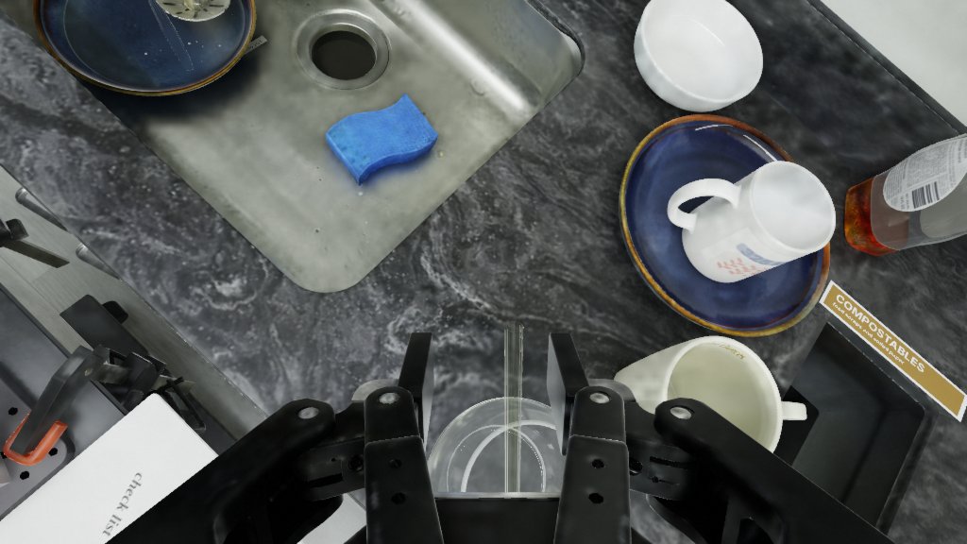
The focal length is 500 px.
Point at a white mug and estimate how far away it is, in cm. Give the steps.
Position in the image: (802, 222)
Edges: (739, 180), (772, 267)
Span in pixels = sqrt((772 - 739)^2 + (267 - 180)^2) = 93 px
True span ≈ 7.9 cm
Depth = focal length * true span / span in pixels = 500 * 7.9 / 93 = 42.5 cm
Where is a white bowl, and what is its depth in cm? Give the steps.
Position in the image: (692, 60)
Edges: (634, 56), (762, 56)
Span in pixels = 762 - 634 = 128 px
True span ≈ 13.9 cm
Depth = focal length * true span / span in pixels = 500 * 13.9 / 128 = 54.3 cm
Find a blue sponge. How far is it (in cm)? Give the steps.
Position in the image: (365, 143)
Edges: (338, 158), (424, 117)
Span in pixels = sqrt((424 - 338)^2 + (158 - 117)^2) = 95 px
True span ≈ 11.7 cm
Depth = focal length * true span / span in pixels = 500 * 11.7 / 95 = 61.6 cm
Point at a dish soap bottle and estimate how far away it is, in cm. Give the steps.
Position in the image: (879, 229)
Edges: (900, 161), (919, 245)
Span in pixels = sqrt((919 - 900)^2 + (245 - 161)^2) = 86 px
True span ≈ 8.8 cm
Depth = focal length * true span / span in pixels = 500 * 8.8 / 86 = 51.2 cm
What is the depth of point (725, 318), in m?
0.474
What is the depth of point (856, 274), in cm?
54.1
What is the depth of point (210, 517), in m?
0.090
